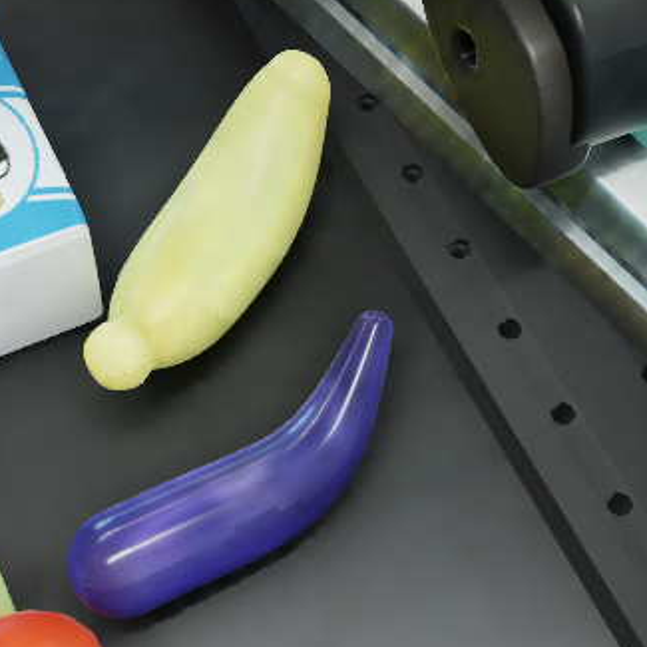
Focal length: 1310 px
the purple eggplant located at [128, 580] or the toy banana located at [257, 182] farther away:
the toy banana
the point at [198, 341] depth from viewpoint:
30 centimetres
depth of the point at [349, 564]:
30 centimetres
the point at [351, 628] depth:
30 centimetres
the purple eggplant located at [128, 580] to the toy banana located at [257, 182] dist:
10 centimetres
camera depth of the point at [243, 502]:
28 centimetres
